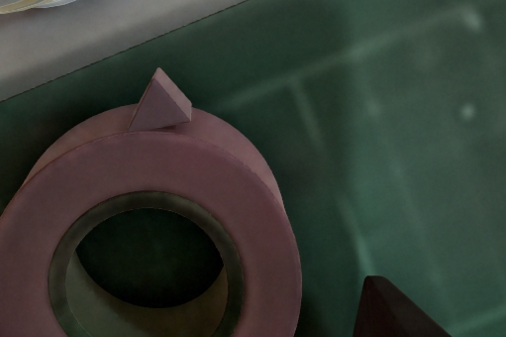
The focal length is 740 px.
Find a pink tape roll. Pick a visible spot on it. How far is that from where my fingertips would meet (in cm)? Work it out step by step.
Where the fingertips would meet: pixel (161, 306), depth: about 11.3 cm
Pink tape roll: pixel (41, 294), depth: about 9.6 cm
Forward = object depth - fingertip depth = 9.6 - 11.3 = -1.7 cm
Right of the fingertips: about -1.4 cm
Down from the fingertips: about -0.6 cm
Total distance = sqrt(forward^2 + right^2 + down^2) = sqrt((-1.7)^2 + (-1.4)^2 + (-0.6)^2) = 2.3 cm
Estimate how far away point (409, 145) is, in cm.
11.7
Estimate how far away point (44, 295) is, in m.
0.096
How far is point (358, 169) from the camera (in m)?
0.118
